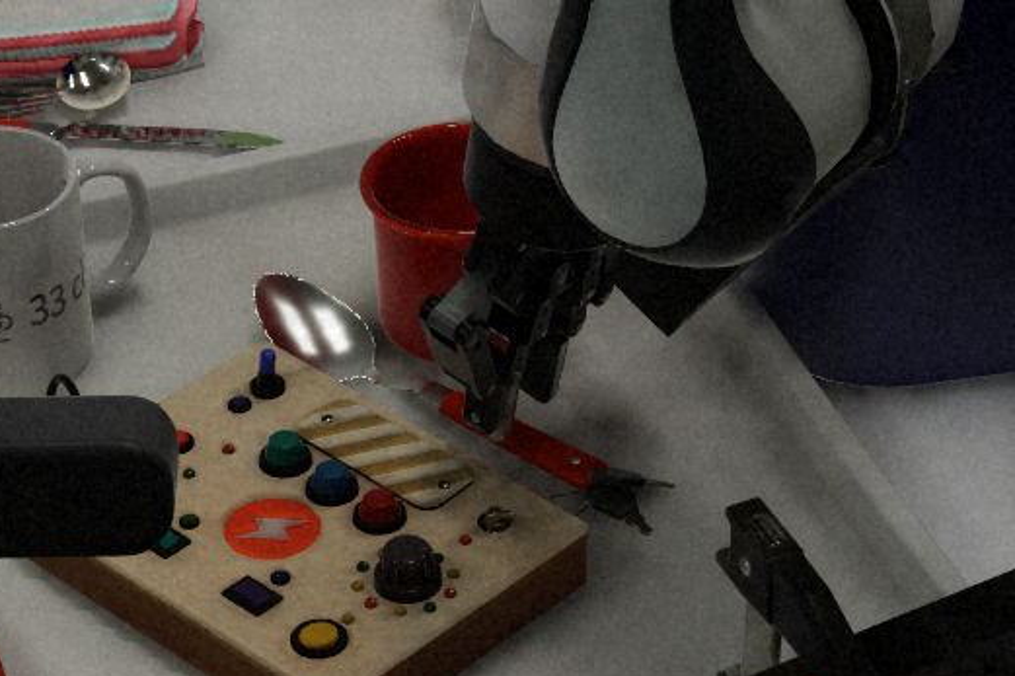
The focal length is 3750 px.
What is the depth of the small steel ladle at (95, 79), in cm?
187.5
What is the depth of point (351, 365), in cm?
165.7
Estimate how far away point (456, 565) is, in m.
1.503
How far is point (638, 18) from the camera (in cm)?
126.2
